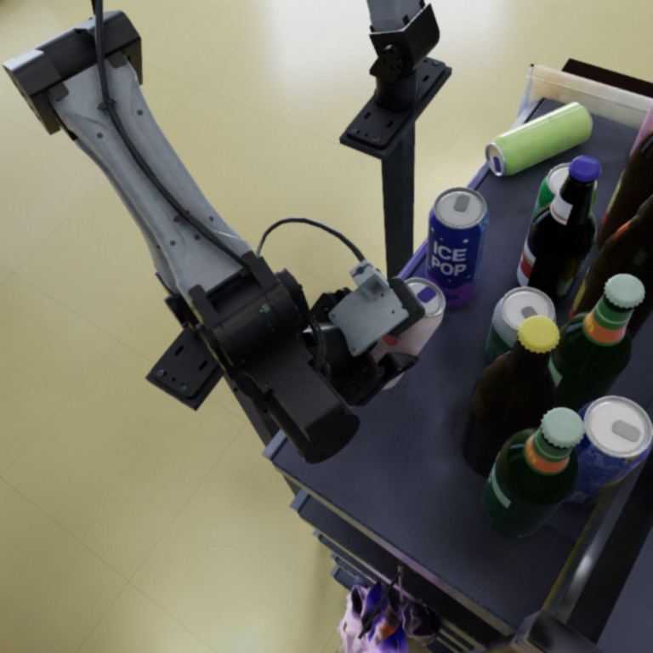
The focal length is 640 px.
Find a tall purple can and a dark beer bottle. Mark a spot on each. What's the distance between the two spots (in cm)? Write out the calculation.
Tall purple can: pixel (454, 248), depth ≈ 70.2 cm
Dark beer bottle: pixel (551, 232), depth ≈ 69.0 cm
Offset in the image plane ≈ 10.4 cm
Depth offset = 70.2 − 69.0 = 1.2 cm
Distance = √(offset in the image plane² + depth offset²) = √(10.4² + 1.2²) = 10.5 cm
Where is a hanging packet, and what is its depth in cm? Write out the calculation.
Position in the image: (418, 618)
Opposite edges: (405, 607), (436, 638)
Size in the image = √((436 − 405)² + (638 − 607)²) = 44 px
True size ≈ 6.4 cm
Distance = focal length × true size / size in the image = 640 × 6.4 / 44 = 93.1 cm
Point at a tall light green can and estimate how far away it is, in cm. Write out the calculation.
Position in the image: (551, 133)
Opposite edges: (530, 120), (547, 158)
Size in the image = √((547 − 530)² + (158 − 120)²) = 42 px
True size ≈ 5.7 cm
Distance = focal length × true size / size in the image = 640 × 5.7 / 42 = 86.9 cm
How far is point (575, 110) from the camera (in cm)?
88.6
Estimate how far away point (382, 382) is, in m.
0.62
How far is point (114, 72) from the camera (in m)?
0.46
